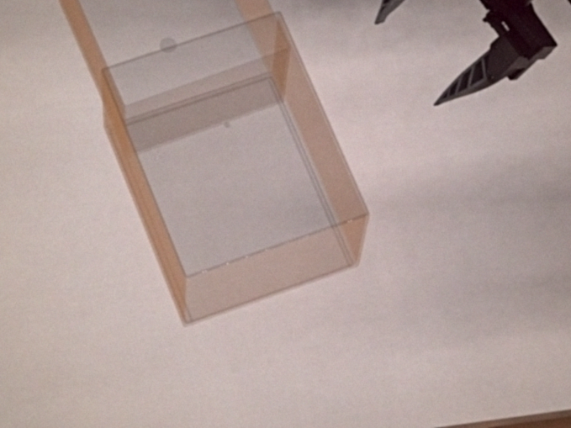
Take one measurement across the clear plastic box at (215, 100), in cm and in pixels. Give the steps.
Physical size ≈ 17.5 cm
Edge pixels: (110, 143), (304, 65)
Size in the image = √((304 − 110)² + (143 − 65)²) = 209 px
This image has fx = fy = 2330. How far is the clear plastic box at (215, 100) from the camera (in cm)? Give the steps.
Distance = focal length × physical size / size in the image = 2330 × 17.5 / 209 = 195.1 cm
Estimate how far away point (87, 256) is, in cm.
189.7
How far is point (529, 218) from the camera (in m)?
1.931
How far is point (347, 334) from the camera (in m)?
1.881
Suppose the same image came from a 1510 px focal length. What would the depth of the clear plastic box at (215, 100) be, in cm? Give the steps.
Distance = focal length × physical size / size in the image = 1510 × 17.5 / 209 = 126.4 cm
